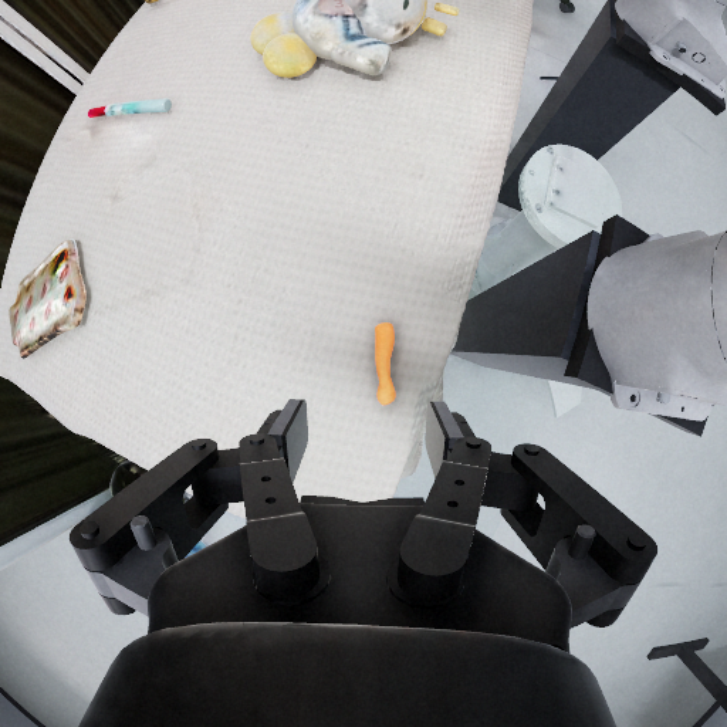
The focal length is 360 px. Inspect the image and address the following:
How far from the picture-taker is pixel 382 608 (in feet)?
0.175

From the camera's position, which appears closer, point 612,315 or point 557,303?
point 612,315

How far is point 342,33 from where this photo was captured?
0.833 feet

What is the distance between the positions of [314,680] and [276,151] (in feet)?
1.281

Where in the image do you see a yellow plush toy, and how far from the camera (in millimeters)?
[318,31], 253 millimeters

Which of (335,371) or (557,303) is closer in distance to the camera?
(335,371)

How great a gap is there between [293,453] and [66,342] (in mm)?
402

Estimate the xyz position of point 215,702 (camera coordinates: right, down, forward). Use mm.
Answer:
(-11, 26, 18)

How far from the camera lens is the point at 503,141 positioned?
0.305m

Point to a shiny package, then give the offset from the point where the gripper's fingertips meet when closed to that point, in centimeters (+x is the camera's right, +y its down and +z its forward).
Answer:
(60,287), offset (-35.2, -11.4, 16.0)

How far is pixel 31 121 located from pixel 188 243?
55.6 cm

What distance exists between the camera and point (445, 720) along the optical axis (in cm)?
1.7

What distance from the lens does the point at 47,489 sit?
0.642 metres

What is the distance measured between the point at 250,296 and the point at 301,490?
0.623ft

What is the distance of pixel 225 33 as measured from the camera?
31.4cm

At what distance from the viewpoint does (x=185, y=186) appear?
324mm

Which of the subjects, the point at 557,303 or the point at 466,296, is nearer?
the point at 466,296

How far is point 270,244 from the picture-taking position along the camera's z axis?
32.2 centimetres

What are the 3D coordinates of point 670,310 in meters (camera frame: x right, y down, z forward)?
(0.215, -0.037, 0.190)
